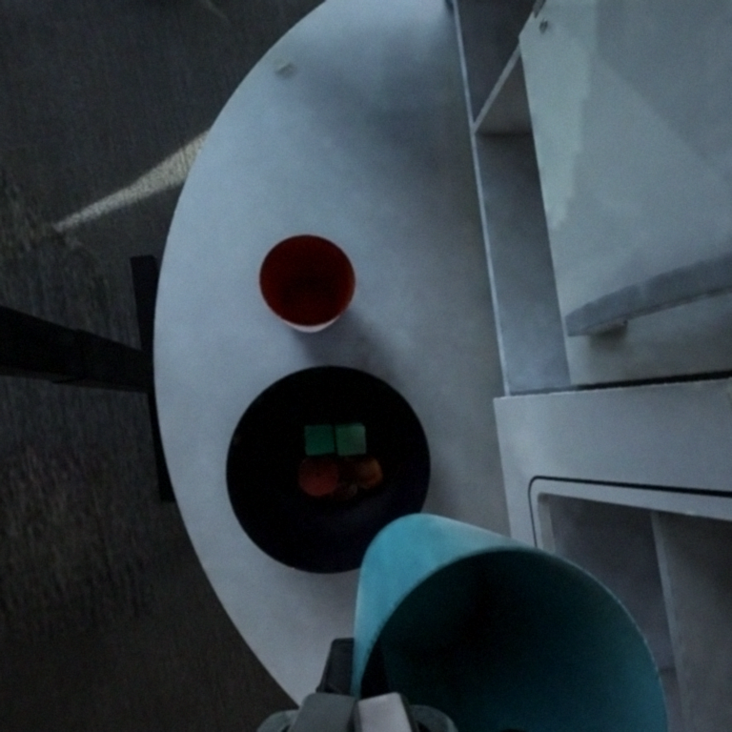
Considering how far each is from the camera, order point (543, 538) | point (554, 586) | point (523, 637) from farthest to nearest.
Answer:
point (543, 538)
point (523, 637)
point (554, 586)

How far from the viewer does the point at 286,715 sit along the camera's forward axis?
0.296ft

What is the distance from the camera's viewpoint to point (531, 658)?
0.484 ft

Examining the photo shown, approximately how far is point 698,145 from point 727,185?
0.075 feet

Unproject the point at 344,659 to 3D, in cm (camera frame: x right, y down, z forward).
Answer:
(-0.5, 7.4, 10.6)

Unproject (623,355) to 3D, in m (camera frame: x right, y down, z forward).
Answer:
(0.133, -0.006, 0.218)

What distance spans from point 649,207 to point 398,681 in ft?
0.739

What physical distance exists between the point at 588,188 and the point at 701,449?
14.5 centimetres

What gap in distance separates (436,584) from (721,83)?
0.223m

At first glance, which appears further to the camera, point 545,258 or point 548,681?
point 545,258

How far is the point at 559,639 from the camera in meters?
0.138

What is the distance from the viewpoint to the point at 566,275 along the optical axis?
259mm

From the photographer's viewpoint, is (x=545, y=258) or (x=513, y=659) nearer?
(x=513, y=659)

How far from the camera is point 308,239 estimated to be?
355mm

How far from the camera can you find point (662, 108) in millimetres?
182

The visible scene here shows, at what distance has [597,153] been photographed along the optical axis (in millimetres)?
224

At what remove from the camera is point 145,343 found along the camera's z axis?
1014mm

